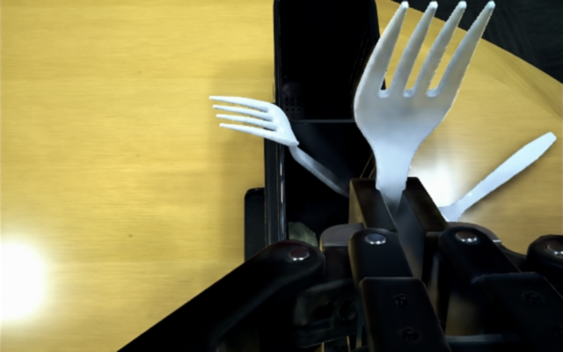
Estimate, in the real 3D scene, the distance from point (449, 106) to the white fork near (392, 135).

0.7 inches

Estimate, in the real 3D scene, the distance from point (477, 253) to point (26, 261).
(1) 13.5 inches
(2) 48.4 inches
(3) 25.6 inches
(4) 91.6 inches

1

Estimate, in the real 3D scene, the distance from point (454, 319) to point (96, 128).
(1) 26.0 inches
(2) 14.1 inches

2

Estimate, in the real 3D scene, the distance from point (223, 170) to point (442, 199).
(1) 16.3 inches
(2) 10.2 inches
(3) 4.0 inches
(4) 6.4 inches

4

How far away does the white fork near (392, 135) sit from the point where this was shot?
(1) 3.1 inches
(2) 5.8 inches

2

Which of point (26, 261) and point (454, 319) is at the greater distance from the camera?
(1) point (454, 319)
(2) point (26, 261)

2

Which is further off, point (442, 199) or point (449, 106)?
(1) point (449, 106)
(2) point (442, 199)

2

